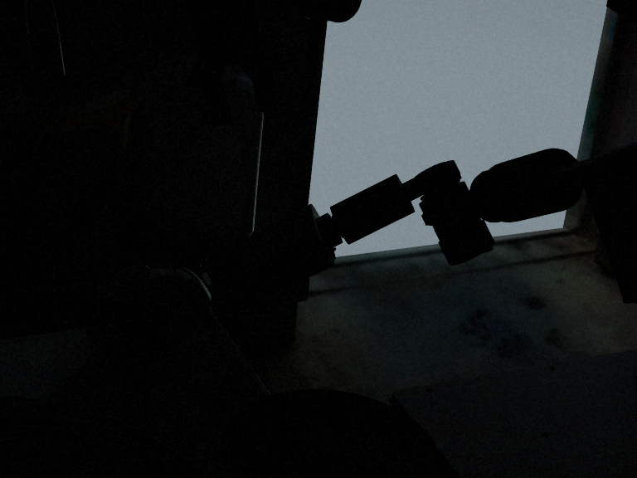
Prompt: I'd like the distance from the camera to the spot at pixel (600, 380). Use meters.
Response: 2.4

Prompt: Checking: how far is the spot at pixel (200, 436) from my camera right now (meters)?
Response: 1.5

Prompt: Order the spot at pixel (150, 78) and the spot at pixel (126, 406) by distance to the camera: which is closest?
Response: spot at pixel (126, 406)

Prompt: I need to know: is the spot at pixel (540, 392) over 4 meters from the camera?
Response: no

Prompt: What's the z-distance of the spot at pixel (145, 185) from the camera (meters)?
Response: 2.4

